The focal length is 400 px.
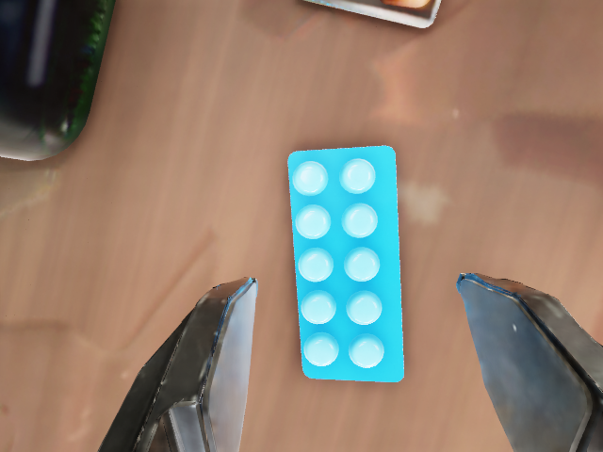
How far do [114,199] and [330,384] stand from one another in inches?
4.57

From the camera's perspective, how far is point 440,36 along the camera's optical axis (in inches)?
5.97

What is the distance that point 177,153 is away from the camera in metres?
0.16

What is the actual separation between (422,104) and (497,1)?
0.05 metres

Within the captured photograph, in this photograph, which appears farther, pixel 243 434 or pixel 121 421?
pixel 243 434

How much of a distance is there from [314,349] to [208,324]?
0.299 ft

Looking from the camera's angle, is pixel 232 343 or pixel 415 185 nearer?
pixel 232 343

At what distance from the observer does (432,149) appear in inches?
6.06

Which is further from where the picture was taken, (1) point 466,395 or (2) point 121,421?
(1) point 466,395

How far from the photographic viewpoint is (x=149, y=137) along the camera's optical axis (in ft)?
0.53

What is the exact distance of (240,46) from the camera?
0.513ft

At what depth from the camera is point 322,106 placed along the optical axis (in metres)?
0.16

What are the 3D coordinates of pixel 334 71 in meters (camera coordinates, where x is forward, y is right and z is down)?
(0.155, 0.013, -0.060)

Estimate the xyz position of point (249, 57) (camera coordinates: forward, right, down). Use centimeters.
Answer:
(15.6, -2.1, -6.6)

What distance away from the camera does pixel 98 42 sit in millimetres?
154

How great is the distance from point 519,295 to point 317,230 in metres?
0.08

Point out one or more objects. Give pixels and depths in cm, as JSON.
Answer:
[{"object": "blue blister pack", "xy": [344, 185], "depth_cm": 15.2}]

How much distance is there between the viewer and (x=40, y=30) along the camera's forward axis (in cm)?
12.5
